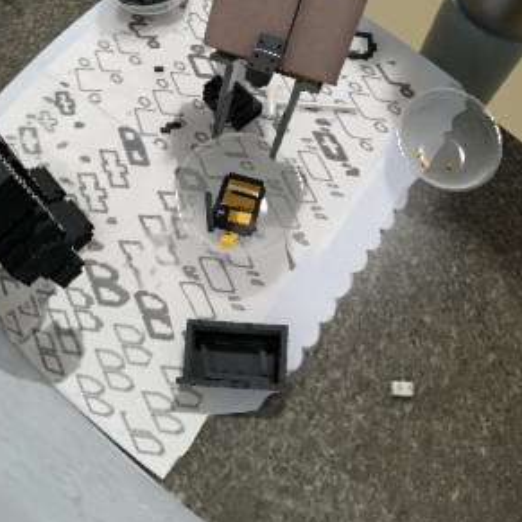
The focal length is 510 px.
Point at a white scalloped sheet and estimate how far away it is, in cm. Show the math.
Location: (357, 228)
Endpoints: (322, 237), (365, 265)
Apparent size = √((365 − 322)² + (265 − 237)²) = 51 px
Physical size ≈ 6.3 cm
Depth = focal length × physical size ÷ apparent size = 510 × 6.3 ÷ 51 = 63.0 cm
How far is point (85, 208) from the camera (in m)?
0.609
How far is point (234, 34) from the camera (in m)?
0.487
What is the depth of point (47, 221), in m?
0.381
